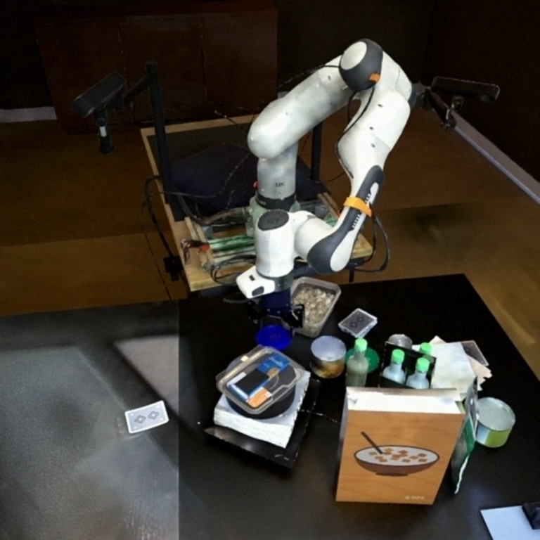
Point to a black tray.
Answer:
[245,443]

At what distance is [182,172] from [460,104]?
0.961m

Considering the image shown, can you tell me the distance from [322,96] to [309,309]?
558mm

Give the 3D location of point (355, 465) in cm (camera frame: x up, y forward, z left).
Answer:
(-36.0, 95.6, -15.7)

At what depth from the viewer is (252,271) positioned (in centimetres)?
120.4

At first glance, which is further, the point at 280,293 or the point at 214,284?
the point at 214,284

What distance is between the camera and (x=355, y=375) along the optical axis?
1188 millimetres

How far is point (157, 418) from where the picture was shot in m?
1.189

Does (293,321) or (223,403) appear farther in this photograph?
(293,321)

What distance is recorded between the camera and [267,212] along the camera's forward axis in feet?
3.726

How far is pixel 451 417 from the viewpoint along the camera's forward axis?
858 millimetres

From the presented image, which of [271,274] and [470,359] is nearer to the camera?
[271,274]

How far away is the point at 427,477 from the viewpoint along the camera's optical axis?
0.969 m

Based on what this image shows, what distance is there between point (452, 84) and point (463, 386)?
30.91 inches

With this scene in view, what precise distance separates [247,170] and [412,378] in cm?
103.1

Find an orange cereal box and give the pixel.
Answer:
[399,454]

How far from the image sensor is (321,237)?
1116 millimetres

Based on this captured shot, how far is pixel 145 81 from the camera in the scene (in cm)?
152.5

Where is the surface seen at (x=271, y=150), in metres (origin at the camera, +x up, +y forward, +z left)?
(0.307, 1.340, -0.005)
